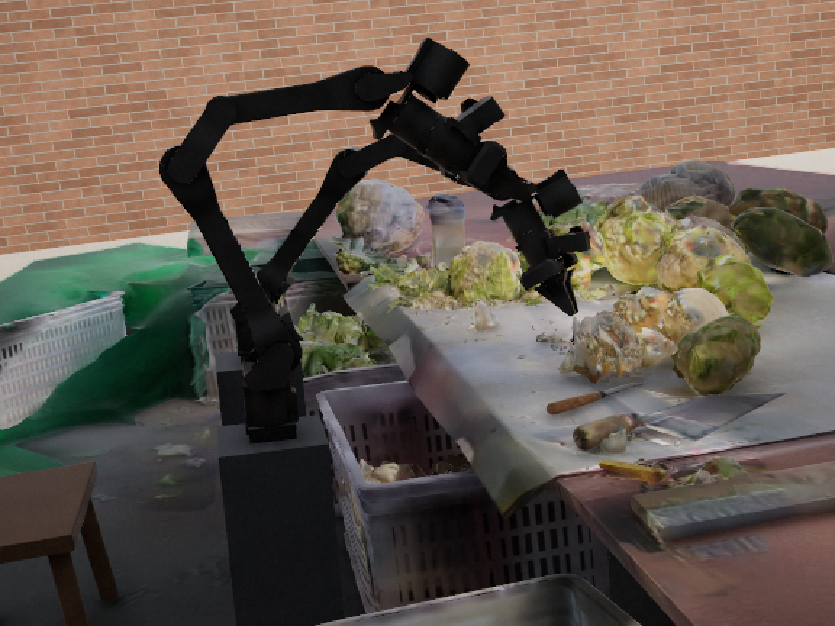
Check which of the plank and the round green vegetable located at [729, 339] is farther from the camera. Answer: the round green vegetable
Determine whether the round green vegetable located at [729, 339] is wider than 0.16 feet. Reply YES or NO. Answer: YES
